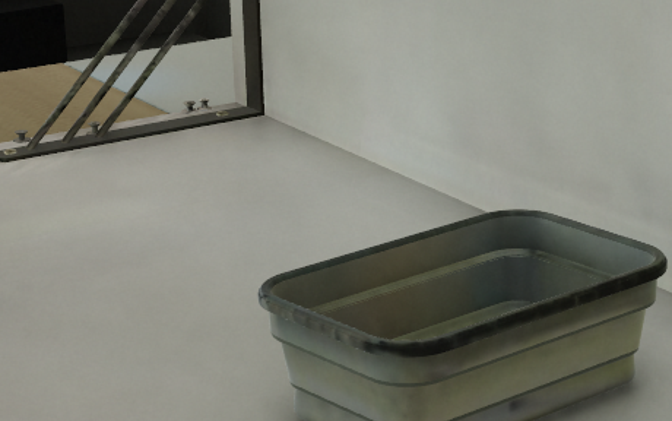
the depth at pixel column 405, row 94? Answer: 1.26m.
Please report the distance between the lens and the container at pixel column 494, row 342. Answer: 0.87m.
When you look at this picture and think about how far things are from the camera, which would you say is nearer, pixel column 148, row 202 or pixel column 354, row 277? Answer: Pixel column 354, row 277.
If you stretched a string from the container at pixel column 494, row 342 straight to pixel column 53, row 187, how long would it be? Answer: 0.47m.
